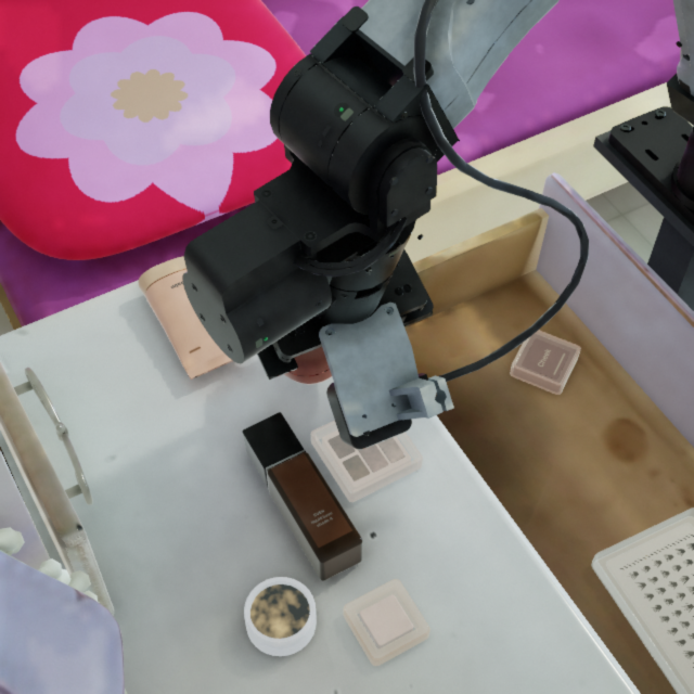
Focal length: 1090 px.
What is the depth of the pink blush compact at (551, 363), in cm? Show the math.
True size ≈ 5.1 cm
Opposite edges: (518, 350), (571, 371)
Size in pixels = √((571 − 518)² + (371 − 350)²) = 57 px
Distance = focal length × true size ÷ size in pixels = 1090 × 5.1 ÷ 57 = 97.5 cm
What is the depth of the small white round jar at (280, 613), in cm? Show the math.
True size ≈ 4.8 cm
Opposite edges: (280, 576), (280, 656)
Size in pixels = 656 − 576 = 80 px
Distance = focal length × true size ÷ size in pixels = 1090 × 4.8 ÷ 80 = 65.4 cm
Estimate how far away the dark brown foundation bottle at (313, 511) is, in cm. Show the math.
True size ≈ 8.4 cm
Opposite edges: (282, 459), (347, 569)
Size in pixels = √((347 − 282)² + (569 − 459)²) = 128 px
Distance = focal length × true size ÷ size in pixels = 1090 × 8.4 ÷ 128 = 71.5 cm
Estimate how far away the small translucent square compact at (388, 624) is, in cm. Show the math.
True size ≈ 4.3 cm
Opposite edges: (369, 591), (403, 651)
Size in pixels = √((403 − 369)² + (651 − 591)²) = 69 px
Distance = focal length × true size ÷ size in pixels = 1090 × 4.3 ÷ 69 = 67.9 cm
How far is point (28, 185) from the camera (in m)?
1.120
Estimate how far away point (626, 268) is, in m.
0.940
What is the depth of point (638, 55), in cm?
138.5
